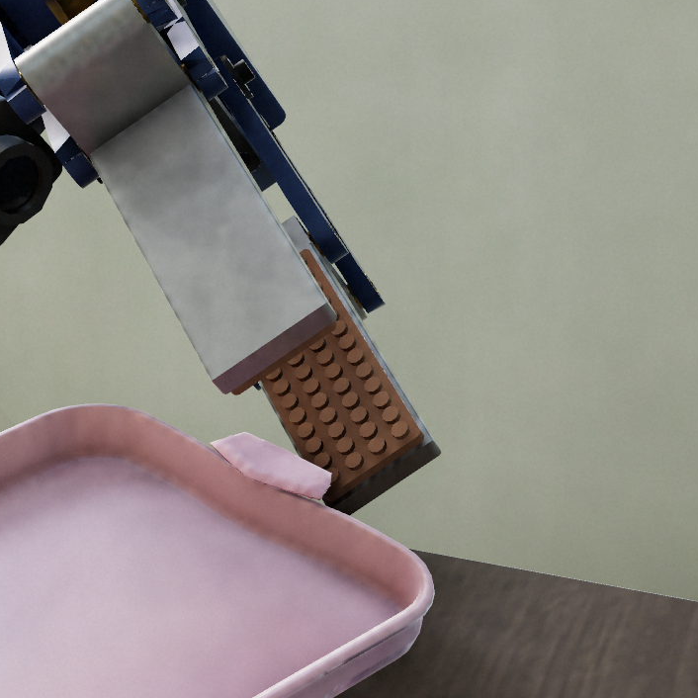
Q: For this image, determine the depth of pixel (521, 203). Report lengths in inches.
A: 55.4 inches
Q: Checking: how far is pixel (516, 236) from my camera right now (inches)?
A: 55.9 inches
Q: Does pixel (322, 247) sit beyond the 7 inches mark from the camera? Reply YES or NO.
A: YES
